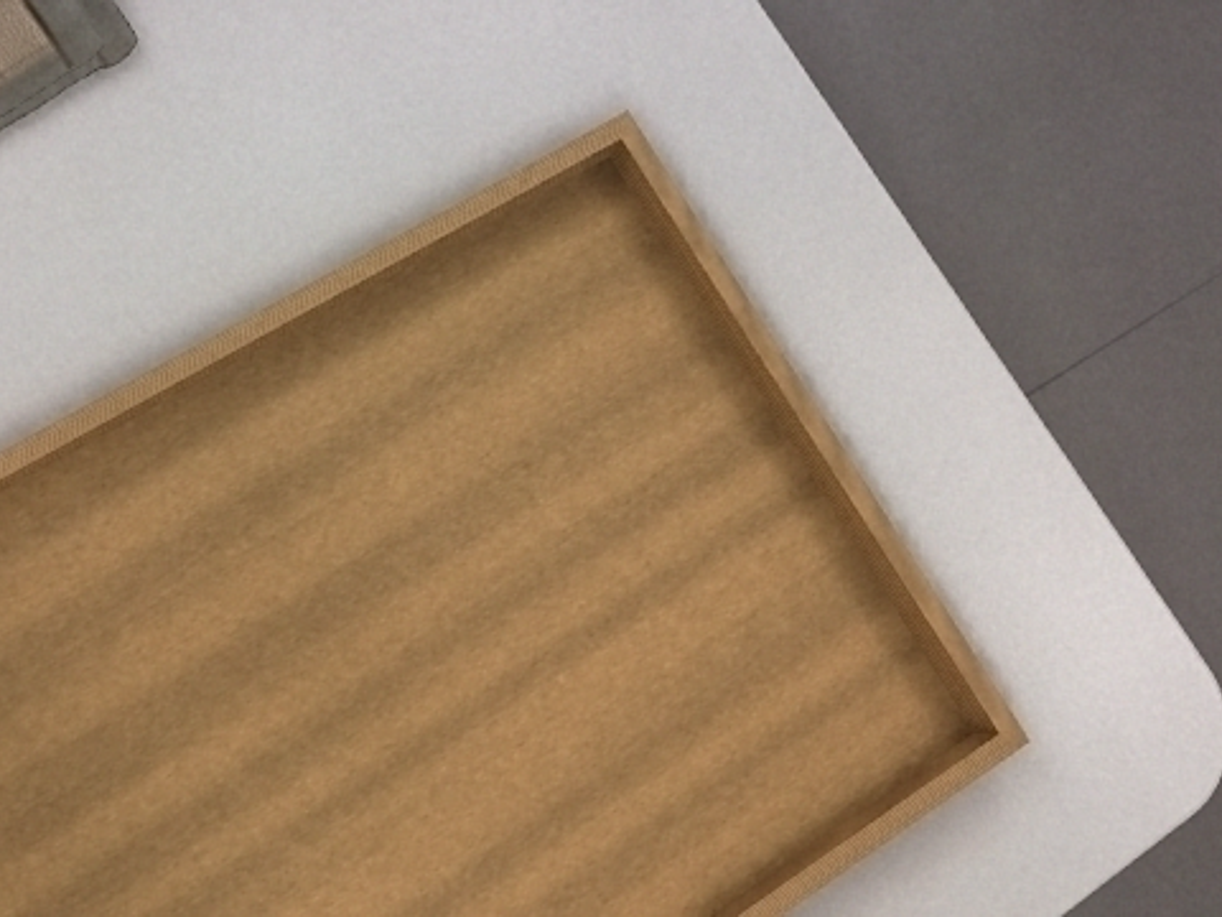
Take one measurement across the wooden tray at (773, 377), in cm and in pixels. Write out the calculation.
Physical size ≈ 24.6 cm
Opposite edges: (621, 138), (1003, 738)
Size in pixels = √((1003 − 621)² + (738 − 138)²) = 711 px
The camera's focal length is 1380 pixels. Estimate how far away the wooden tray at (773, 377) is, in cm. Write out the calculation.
Distance = focal length × physical size ÷ size in pixels = 1380 × 24.6 ÷ 711 = 47.7 cm
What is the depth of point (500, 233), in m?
0.498
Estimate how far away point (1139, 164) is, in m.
1.456
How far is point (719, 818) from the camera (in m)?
0.471
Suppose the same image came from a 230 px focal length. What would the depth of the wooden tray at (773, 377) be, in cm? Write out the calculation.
Distance = focal length × physical size ÷ size in pixels = 230 × 24.6 ÷ 711 = 8.0 cm
